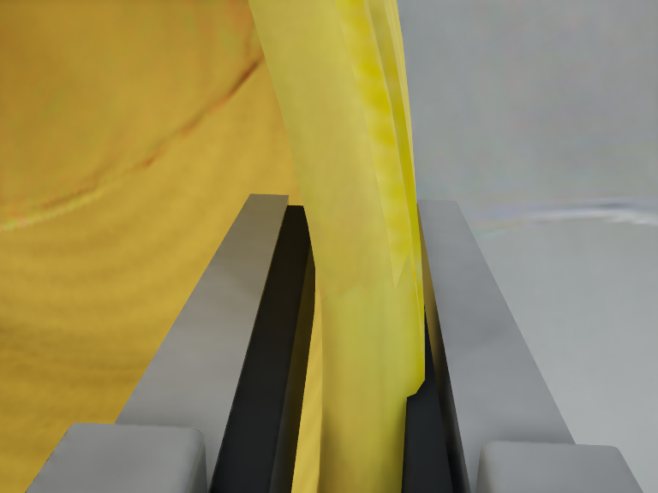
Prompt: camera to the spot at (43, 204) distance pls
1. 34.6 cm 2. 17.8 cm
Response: 2.

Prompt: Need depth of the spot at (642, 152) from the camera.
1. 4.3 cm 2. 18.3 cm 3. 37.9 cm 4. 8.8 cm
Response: 2.

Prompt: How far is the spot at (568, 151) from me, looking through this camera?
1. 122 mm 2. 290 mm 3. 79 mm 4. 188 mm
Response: 4.

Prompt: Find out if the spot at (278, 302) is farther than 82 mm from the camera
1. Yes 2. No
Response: 2.

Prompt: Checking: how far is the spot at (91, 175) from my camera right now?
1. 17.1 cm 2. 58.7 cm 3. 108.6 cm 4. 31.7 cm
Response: 1.

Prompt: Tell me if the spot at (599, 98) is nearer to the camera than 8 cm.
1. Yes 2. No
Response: 2.

